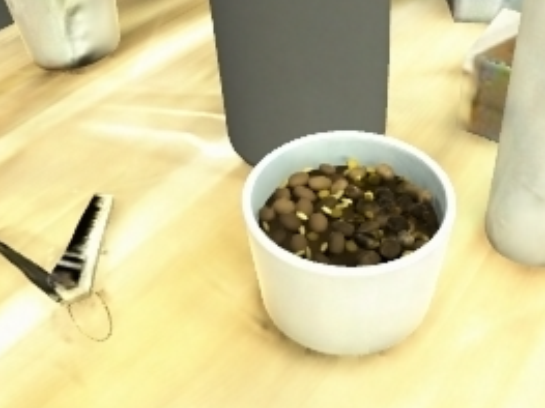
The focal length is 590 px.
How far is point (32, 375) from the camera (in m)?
0.236
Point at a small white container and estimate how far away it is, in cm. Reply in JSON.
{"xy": [382, 303], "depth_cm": 19.8}
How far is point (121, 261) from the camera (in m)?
0.285
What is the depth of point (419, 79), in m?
0.380
